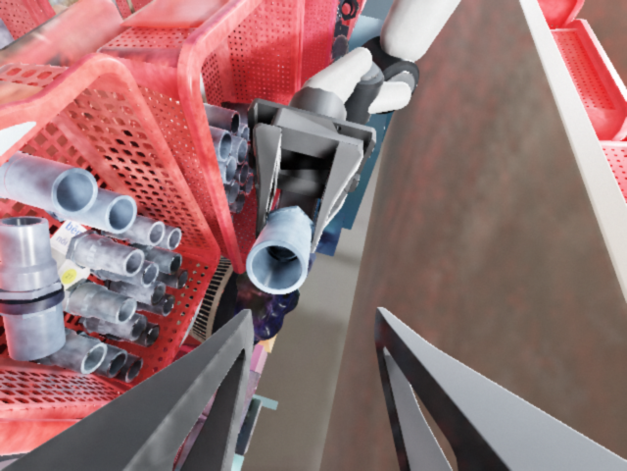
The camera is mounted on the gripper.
Distance of pixel (317,190) relative to pixel (290,235)?
1) 10.8 cm
2) 5.2 cm
3) 7.5 cm
4) 3.6 cm
1)
Give an estimate of the distance between pixel (223,61) and the grey hex-ended fitting near (272,258).
1) 19.9 cm
2) 39.2 cm
3) 77.0 cm
2)
Range to pixel (145,183)?
1) 28.9 cm
2) 45.3 cm
1)
I want to know how far pixel (613,136) is from the camera.
1) 31.5 cm
2) 15.1 cm
3) 65.8 cm
4) 137.0 cm
1)
Which object, pixel (290,235) or the grey hex-ended fitting near (272,258), has more distance to the camera?
1) pixel (290,235)
2) the grey hex-ended fitting near (272,258)
2)
Which is the closer of the two, pixel (223,61) or pixel (8,441)?
1) pixel (8,441)
2) pixel (223,61)
1)
If I drew a straight line from pixel (145,183) to pixel (146,158), how long would it be?
1) 15.3 cm
2) 8.2 cm
3) 4.4 cm
3)
